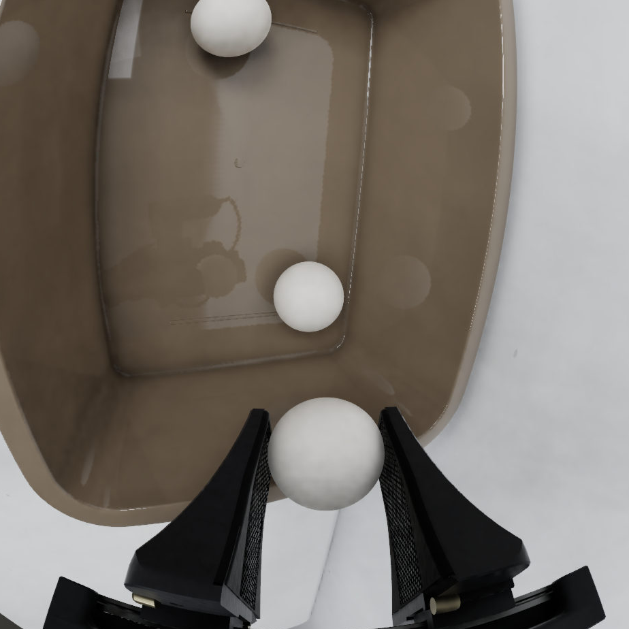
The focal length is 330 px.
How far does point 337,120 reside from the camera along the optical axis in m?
0.180

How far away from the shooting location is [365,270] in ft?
0.701

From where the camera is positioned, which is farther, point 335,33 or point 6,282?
point 335,33

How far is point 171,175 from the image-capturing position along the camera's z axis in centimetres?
15.4

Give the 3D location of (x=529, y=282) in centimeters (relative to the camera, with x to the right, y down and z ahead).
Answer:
(10.6, -1.5, 14.0)

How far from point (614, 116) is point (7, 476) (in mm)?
432

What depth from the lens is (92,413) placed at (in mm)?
138

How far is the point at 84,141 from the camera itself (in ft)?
0.383

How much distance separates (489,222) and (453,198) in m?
0.024

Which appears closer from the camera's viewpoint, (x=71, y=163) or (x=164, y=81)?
(x=71, y=163)

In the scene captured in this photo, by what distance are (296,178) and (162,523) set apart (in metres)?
0.304

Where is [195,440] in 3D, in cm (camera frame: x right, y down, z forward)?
(-6.1, 6.4, 15.4)

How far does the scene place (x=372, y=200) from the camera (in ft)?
0.650

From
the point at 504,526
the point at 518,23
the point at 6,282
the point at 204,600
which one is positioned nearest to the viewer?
the point at 204,600

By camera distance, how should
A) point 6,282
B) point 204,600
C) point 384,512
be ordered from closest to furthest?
point 204,600 → point 6,282 → point 384,512

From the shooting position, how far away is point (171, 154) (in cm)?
15.0

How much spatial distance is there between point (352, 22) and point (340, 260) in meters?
0.164

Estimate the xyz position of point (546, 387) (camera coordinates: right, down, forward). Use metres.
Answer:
(0.114, 0.036, 0.133)

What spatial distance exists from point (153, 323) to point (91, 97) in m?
0.130

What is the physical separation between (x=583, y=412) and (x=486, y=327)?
7.2cm

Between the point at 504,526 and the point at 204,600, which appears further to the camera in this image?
the point at 504,526

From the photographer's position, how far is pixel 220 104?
0.489ft

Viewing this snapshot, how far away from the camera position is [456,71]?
0.132m
